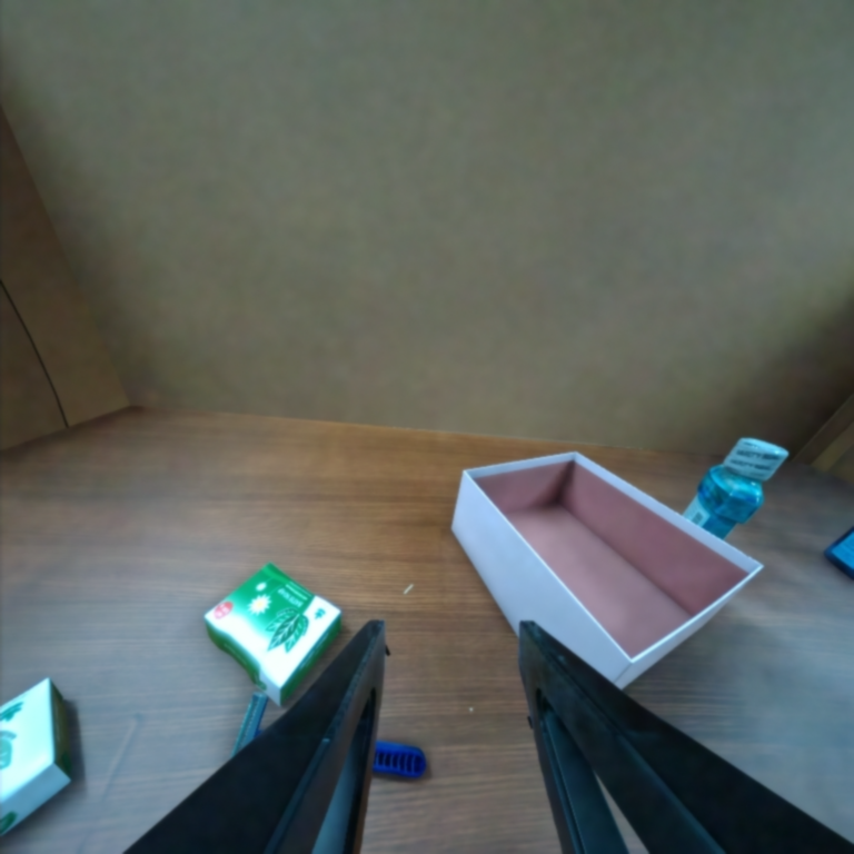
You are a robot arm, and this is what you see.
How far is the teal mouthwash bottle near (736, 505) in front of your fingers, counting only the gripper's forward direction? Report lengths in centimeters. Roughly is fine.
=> 18 centimeters
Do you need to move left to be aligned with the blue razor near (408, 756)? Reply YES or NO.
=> YES
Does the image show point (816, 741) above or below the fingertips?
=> below
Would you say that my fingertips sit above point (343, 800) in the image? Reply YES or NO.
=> YES
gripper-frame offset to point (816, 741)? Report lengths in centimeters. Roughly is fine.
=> 28 centimeters right, 18 centimeters down and 11 centimeters forward
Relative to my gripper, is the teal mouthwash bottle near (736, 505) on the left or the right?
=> right
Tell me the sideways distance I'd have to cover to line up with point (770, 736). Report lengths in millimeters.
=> 249 millimeters right
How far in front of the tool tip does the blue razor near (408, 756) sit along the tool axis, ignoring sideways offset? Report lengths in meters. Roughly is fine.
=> 0.08 meters
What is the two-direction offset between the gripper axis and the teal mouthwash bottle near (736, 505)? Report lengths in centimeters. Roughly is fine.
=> 29 centimeters right and 3 centimeters down
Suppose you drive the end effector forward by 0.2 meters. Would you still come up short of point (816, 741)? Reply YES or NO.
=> NO
